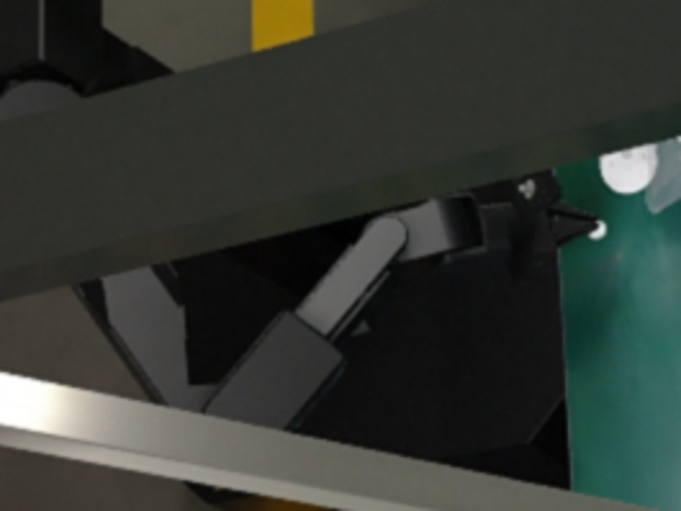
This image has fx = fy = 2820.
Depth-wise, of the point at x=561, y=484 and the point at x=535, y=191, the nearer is the point at x=535, y=191.
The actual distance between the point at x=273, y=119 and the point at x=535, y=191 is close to 1.46 m.
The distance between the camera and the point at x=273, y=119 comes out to 1.47 m.
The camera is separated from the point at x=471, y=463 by 3.70 m.
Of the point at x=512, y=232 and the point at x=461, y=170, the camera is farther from the point at x=512, y=232.
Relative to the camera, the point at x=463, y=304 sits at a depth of 3.74 m.
